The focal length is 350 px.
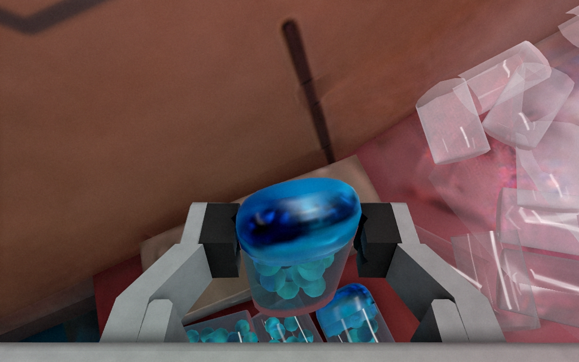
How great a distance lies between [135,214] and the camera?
8.91 inches

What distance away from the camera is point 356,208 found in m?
0.098

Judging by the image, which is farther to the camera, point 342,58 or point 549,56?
point 549,56

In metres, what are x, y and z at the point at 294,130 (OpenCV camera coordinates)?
(0.003, -0.030, 0.213)

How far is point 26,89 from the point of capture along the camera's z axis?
0.134 m

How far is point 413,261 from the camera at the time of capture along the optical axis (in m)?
0.093

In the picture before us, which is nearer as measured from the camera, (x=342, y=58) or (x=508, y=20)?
(x=342, y=58)

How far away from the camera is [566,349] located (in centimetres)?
6.8

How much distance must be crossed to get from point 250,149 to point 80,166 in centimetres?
8.9

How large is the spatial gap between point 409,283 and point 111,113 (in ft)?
0.454

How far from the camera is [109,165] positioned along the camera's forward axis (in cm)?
18.2

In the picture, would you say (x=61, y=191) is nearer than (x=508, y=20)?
Yes

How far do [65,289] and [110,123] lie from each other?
0.252m

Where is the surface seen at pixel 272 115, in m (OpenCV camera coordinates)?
(-0.009, -0.036, 0.194)

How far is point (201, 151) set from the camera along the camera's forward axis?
19.8cm

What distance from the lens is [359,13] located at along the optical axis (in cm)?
16.2

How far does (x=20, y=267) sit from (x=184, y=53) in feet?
0.619
